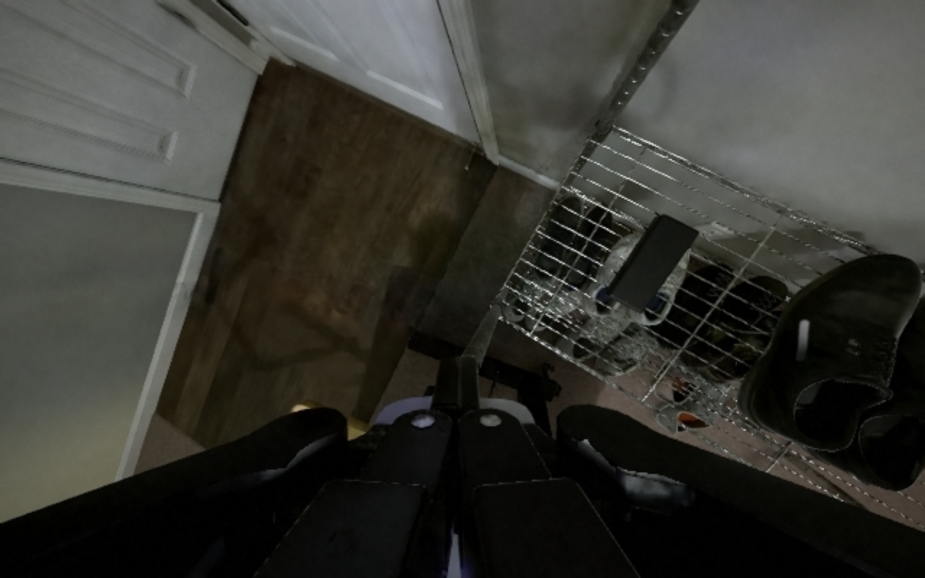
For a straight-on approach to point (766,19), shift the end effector 0.290 m right and 0.272 m up.
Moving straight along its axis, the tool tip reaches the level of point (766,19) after 0.193 m.
